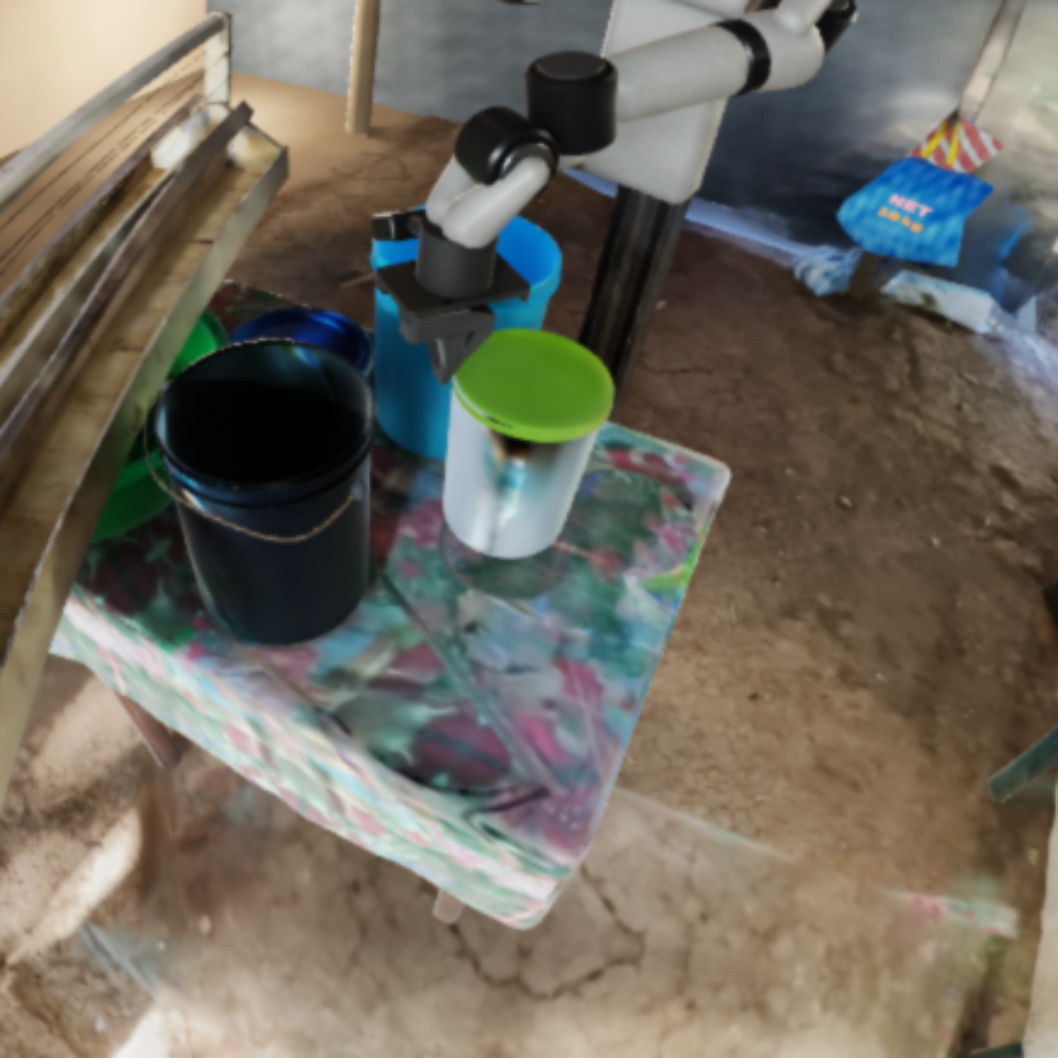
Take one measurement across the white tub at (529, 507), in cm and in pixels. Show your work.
Physical size ≈ 11.8 cm
Edge pixels: (445, 465), (573, 499)
Apparent size = sqrt((573 - 445)^2 + (499 - 465)^2) = 132 px
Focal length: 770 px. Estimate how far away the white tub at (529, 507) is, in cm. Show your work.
Depth = focal length * physical size / apparent size = 770 * 11.8 / 132 = 68.8 cm
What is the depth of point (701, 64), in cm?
48.7
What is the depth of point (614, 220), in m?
1.158
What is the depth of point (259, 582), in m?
0.555
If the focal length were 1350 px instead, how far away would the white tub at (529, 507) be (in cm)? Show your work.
Depth = focal length * physical size / apparent size = 1350 * 11.8 / 132 = 120.7 cm
